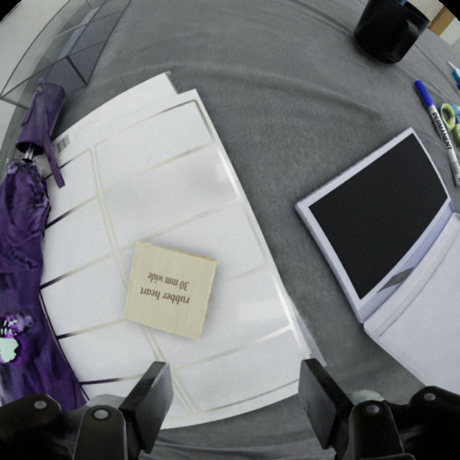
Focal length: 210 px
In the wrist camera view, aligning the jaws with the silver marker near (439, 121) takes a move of 283 mm right and 223 mm up.
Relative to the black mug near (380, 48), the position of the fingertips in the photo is lower.
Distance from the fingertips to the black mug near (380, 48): 368 mm.
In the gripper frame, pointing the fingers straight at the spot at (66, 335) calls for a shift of 151 mm left and 22 mm down.
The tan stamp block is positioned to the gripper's left.
